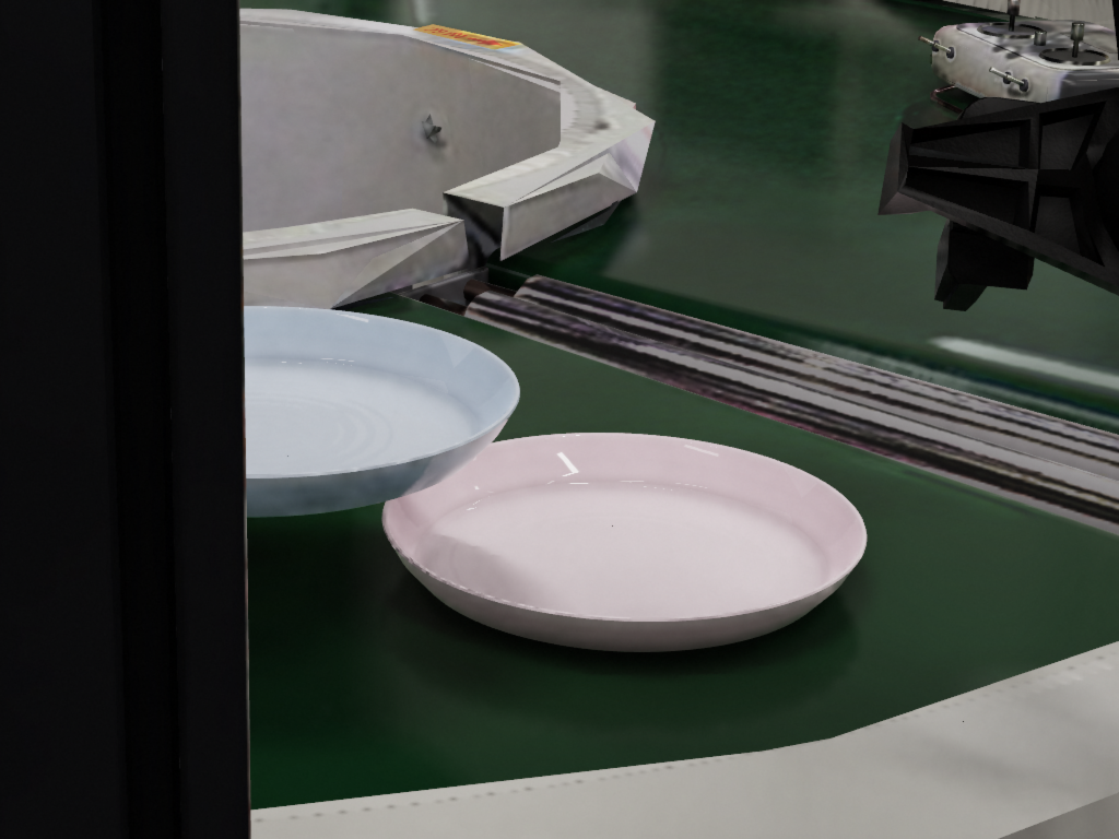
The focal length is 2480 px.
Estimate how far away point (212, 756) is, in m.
0.385
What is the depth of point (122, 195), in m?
0.360
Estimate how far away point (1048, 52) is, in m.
1.642
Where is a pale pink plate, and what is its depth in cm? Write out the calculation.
Position in the image: (605, 500)
Opposite edges: (390, 542), (866, 542)
Apparent size = 866 - 390 = 476 px
Real size ~ 17.6 cm
Depth = focal length * real size / apparent size = 2480 * 17.6 / 476 = 91.7 cm
